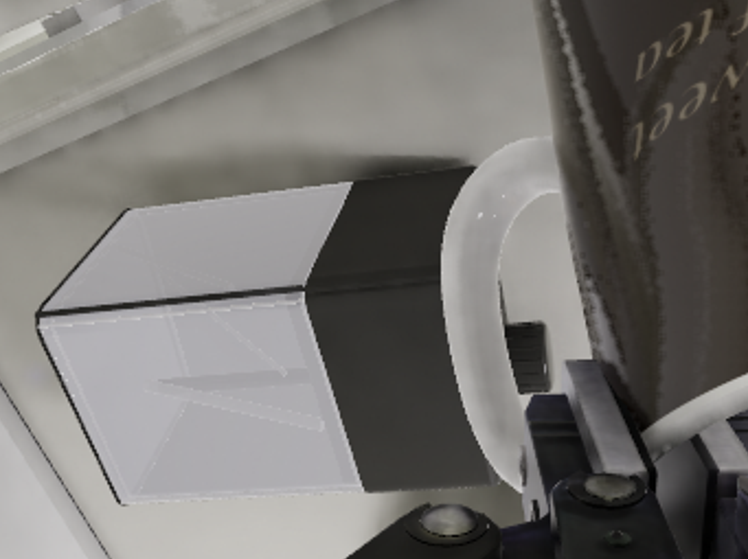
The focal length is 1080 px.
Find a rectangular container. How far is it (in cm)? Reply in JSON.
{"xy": [174, 332], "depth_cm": 34.1}
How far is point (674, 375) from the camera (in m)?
0.134
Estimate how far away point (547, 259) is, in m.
0.399
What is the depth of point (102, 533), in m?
0.494
